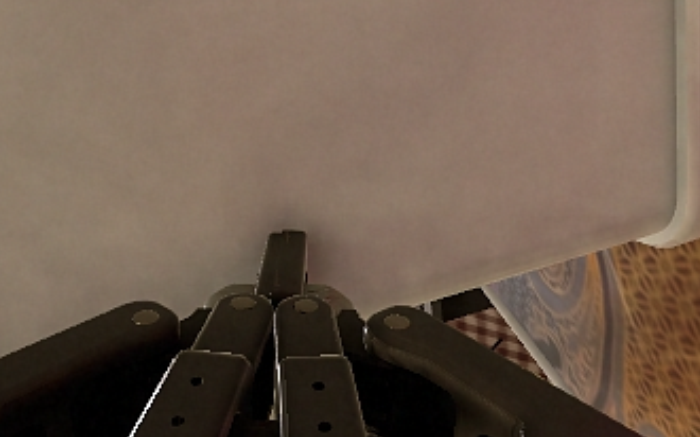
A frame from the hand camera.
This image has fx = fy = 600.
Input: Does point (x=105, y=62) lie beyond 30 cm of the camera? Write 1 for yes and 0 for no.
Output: 0
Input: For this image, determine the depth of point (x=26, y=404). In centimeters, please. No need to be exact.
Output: Its depth is about 10 cm.
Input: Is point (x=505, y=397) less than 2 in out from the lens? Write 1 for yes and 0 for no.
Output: 0
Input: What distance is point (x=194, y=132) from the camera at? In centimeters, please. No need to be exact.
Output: 16 cm, roughly.
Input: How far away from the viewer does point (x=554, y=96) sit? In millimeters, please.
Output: About 179 mm from the camera.
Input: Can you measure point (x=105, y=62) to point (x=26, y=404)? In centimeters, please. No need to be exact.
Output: Estimated: 8 cm.
